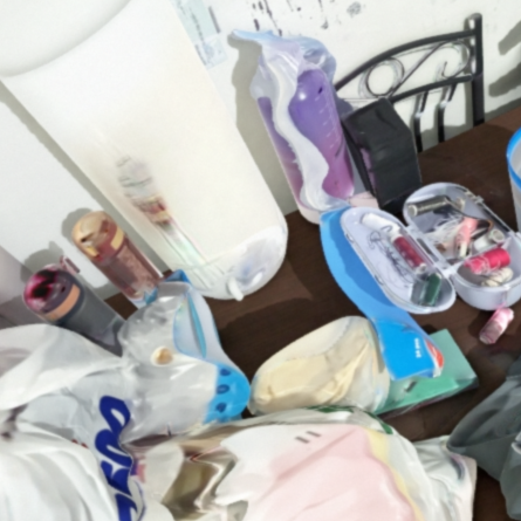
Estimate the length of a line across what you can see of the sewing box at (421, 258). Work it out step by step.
Actual size ≈ 19.8 cm
Edge pixels: (371, 274), (513, 231)
Size in pixels = √((513 − 371)² + (274 − 231)²) = 148 px
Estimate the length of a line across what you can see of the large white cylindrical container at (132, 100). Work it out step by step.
Actual size ≈ 20.2 cm
Edge pixels: (63, 148), (208, 73)
Size in pixels = √((208 − 63)² + (148 − 73)²) = 163 px
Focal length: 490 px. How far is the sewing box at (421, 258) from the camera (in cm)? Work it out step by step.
Distance = focal length × actual size / size in pixels = 490 × 19.8 / 148 = 65.6 cm
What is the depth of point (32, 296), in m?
0.646
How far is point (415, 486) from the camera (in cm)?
50.1
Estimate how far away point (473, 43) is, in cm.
78.6
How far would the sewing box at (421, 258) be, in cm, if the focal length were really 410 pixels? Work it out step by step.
Distance = focal length × actual size / size in pixels = 410 × 19.8 / 148 = 54.9 cm
